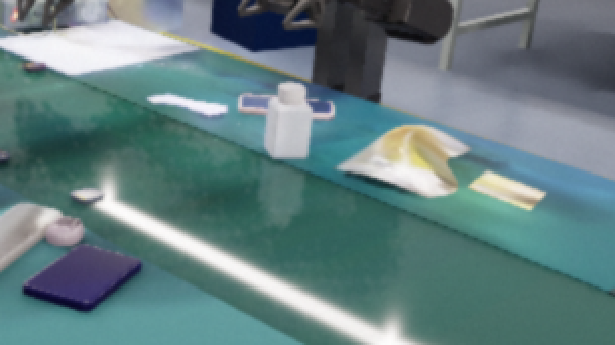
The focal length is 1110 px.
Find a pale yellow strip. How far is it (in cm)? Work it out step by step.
Position in the image: (519, 196)
Edge pixels: (477, 179), (539, 201)
Span in pixels = sqrt((539 - 477)^2 + (201 - 179)^2) = 66 px
True span ≈ 9.9 cm
Distance = focal length * true span / span in pixels = 1110 * 9.9 / 66 = 166.5 cm
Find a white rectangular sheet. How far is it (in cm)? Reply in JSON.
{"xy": [117, 39], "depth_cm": 221.6}
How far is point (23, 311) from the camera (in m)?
1.168
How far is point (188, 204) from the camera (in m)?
1.486
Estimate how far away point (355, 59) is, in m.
2.408
